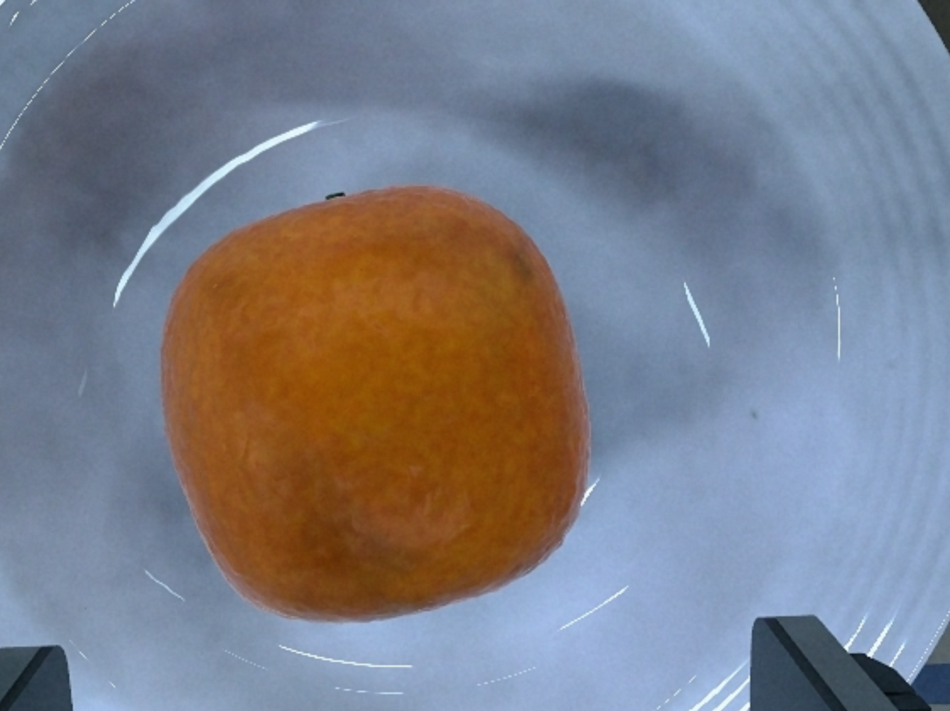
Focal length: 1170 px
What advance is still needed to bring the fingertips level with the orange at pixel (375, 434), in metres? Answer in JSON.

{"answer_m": 0.023}

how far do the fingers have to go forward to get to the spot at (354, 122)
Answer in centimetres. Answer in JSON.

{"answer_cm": 9.3}

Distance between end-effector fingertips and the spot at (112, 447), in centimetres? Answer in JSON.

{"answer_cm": 10.9}

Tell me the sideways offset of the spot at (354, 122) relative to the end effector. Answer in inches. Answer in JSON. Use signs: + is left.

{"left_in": 0.4}

